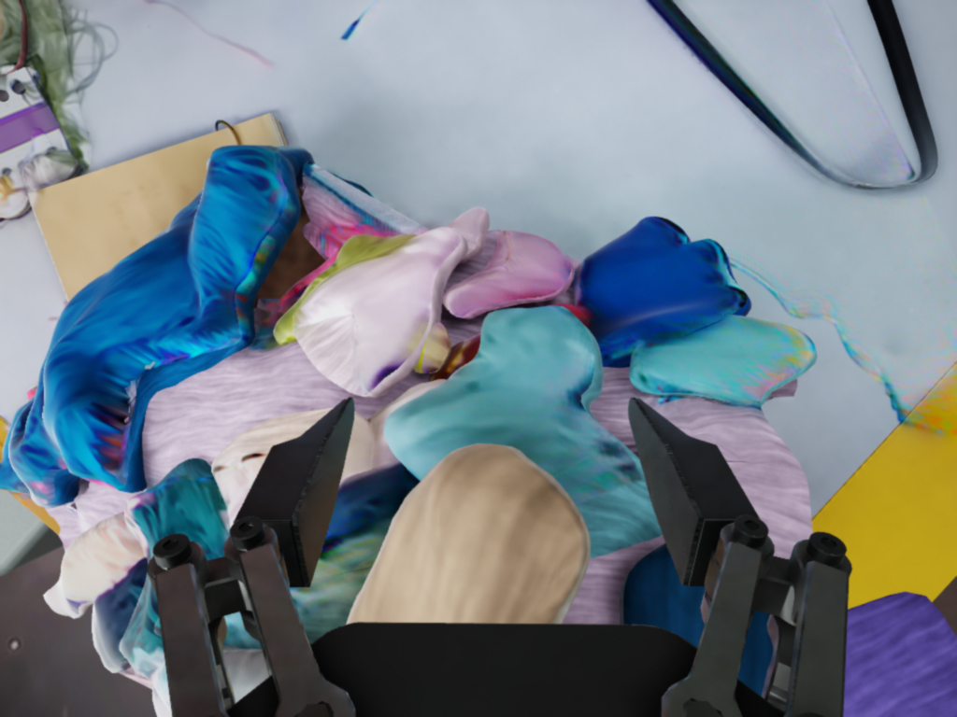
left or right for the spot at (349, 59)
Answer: Left
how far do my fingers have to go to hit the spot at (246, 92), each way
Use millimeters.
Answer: Left: 196 mm, up: 60 mm, forward: 377 mm
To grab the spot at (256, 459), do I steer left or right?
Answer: Left
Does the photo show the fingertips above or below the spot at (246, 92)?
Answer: Below
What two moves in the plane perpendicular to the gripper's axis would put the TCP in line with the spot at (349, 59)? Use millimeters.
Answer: Left: 111 mm, up: 84 mm
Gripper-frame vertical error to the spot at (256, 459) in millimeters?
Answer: Down: 112 mm
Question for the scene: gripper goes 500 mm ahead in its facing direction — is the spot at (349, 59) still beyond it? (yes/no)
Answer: No
